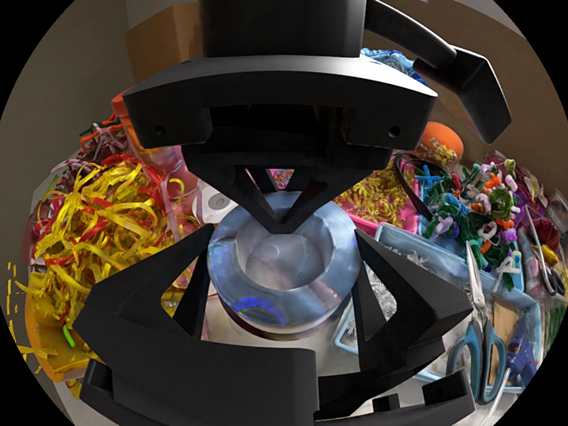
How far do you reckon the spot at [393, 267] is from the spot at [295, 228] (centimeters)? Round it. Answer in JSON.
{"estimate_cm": 7}

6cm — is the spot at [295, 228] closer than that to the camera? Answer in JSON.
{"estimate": false}

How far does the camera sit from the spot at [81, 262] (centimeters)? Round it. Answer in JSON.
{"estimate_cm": 13}

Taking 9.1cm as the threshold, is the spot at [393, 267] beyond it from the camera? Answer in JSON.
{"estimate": false}

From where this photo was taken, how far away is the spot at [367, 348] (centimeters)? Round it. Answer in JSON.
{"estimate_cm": 8}

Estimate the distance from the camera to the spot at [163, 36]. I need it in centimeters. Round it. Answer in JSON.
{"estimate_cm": 33}

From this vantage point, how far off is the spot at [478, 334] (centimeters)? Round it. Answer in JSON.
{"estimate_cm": 11}

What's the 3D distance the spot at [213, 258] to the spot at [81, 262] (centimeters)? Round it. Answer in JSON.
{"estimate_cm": 18}

